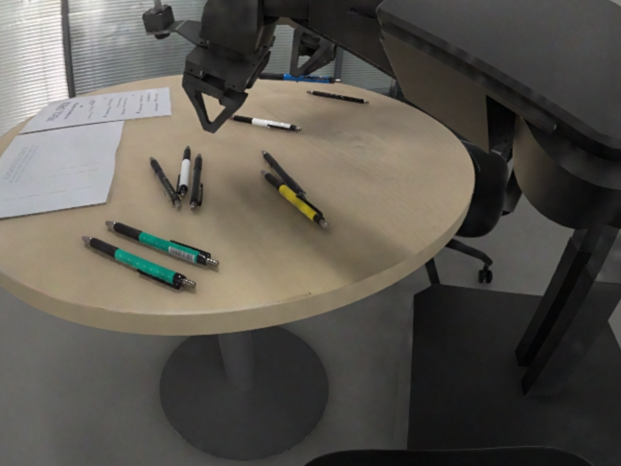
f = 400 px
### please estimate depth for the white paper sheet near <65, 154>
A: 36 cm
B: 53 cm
B

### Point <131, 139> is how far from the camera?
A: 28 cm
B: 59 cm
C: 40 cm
B

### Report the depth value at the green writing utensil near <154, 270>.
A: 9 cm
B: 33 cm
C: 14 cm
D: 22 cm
B

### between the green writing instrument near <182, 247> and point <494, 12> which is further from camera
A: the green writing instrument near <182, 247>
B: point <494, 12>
A

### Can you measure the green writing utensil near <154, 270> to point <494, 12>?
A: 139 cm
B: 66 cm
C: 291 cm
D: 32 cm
D

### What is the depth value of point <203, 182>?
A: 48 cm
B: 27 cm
A

